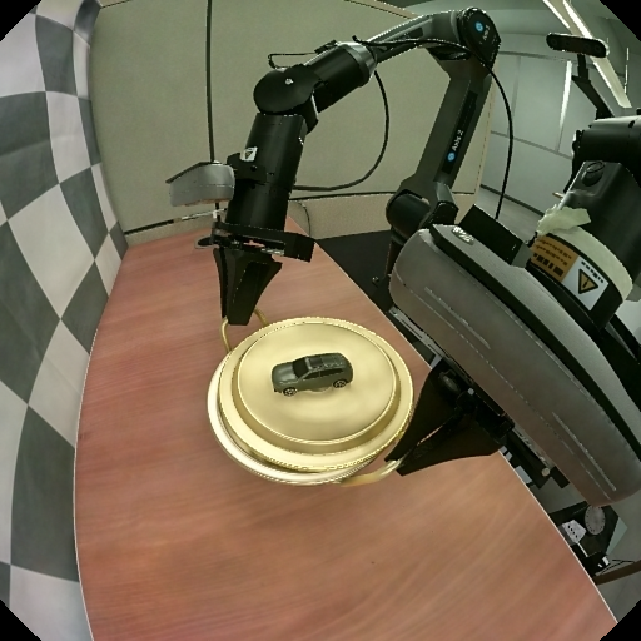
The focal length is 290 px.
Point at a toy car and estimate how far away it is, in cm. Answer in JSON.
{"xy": [328, 366], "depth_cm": 22.9}
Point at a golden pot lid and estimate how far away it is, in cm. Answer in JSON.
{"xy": [256, 418], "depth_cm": 20.2}
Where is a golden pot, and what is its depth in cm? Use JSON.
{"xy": [291, 476], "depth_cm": 18.0}
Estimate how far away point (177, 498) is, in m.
0.214
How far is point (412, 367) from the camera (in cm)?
35.3
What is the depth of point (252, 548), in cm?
18.8
